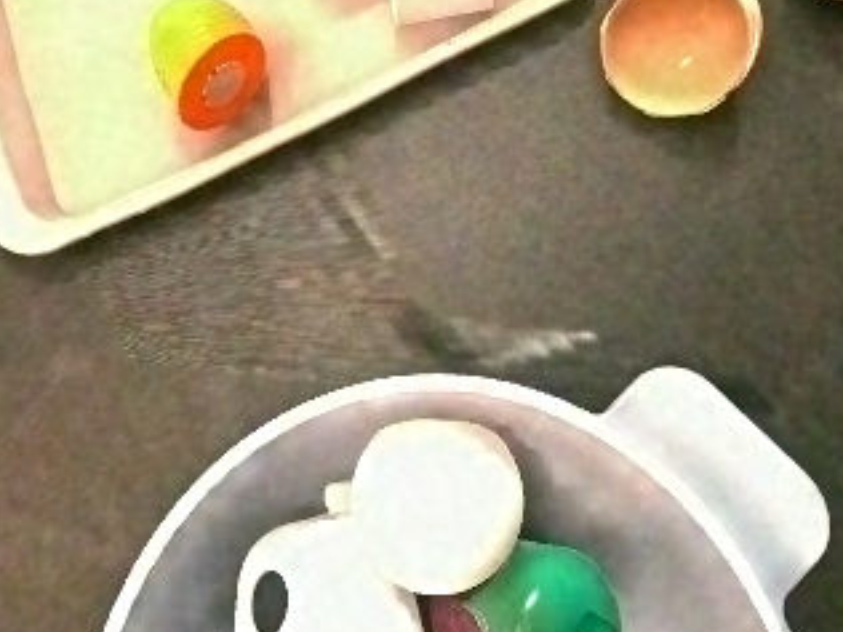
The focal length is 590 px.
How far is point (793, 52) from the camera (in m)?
0.194
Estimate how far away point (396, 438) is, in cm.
12.5
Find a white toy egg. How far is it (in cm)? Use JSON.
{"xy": [433, 505], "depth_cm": 11.5}
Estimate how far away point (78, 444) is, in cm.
17.2
